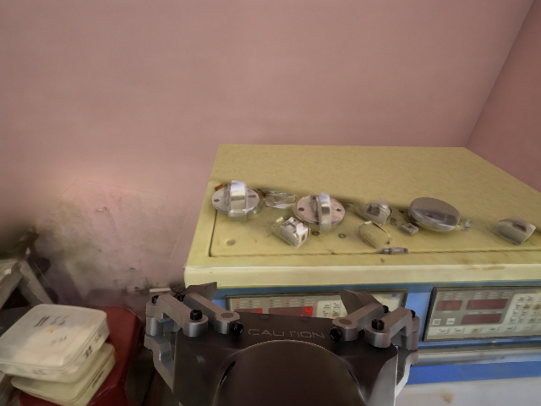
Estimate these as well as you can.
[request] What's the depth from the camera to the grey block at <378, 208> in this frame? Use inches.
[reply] 16.7 in
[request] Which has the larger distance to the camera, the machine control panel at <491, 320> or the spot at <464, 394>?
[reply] The machine control panel at <491, 320>
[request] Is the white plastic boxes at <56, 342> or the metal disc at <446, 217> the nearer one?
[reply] The metal disc
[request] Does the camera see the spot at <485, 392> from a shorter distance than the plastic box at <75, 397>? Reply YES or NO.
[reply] YES
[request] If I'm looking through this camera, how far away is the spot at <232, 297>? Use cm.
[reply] 36.0 cm
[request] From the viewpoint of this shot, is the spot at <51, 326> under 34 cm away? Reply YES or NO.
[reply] NO
